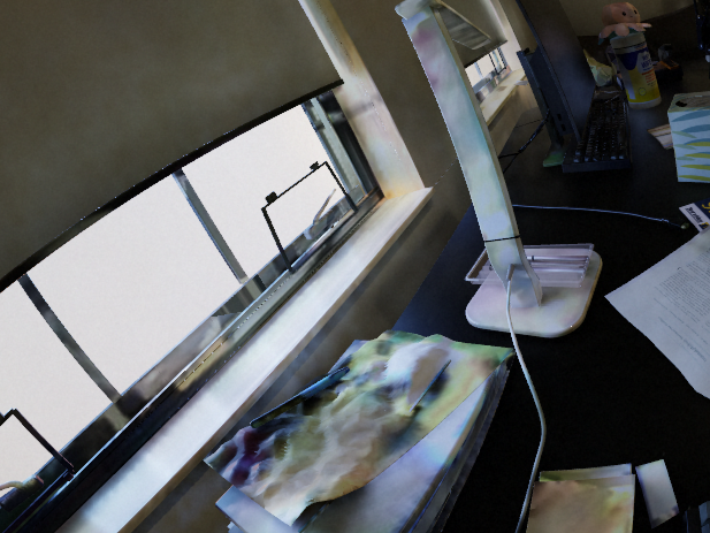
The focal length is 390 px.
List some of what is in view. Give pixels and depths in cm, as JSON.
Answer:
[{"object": "black computer monitor", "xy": [562, 78], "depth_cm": 59.6}, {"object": "white desk lamp", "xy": [435, 56], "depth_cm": 37.7}, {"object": "black keyboard", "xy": [601, 129], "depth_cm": 75.3}]

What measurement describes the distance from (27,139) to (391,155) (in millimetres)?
779

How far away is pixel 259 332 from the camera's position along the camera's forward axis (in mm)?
687

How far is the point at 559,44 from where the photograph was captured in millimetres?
658

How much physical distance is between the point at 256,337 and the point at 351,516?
430 mm

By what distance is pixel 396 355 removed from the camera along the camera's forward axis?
446 mm

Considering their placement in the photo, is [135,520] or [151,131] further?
[151,131]

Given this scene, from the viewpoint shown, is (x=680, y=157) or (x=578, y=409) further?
(x=680, y=157)

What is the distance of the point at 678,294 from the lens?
35.0 centimetres

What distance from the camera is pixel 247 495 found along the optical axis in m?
0.350

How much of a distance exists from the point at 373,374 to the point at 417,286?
1.539 feet

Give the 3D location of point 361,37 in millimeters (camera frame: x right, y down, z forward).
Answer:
(23, -541, 803)

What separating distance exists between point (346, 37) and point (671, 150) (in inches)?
30.18

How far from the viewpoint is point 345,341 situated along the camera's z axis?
27.85 inches

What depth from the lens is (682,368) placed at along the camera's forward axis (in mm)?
279

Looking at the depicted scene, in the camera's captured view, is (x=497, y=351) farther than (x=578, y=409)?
Yes

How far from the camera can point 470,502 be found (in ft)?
0.988

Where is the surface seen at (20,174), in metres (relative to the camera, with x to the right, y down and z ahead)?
(-0.438, -0.114, 0.359)
